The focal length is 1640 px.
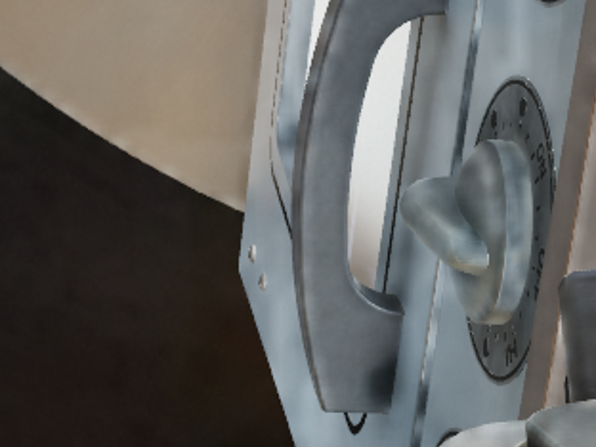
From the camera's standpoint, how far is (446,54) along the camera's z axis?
0.365 meters

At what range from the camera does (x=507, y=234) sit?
297 mm

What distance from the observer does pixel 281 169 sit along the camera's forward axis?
57.7cm

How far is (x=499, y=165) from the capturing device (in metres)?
0.303

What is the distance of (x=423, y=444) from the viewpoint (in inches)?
14.52

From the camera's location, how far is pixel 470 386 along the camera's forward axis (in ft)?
1.093

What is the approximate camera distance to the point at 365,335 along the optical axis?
1.270ft

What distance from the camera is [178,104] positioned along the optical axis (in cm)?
71.0
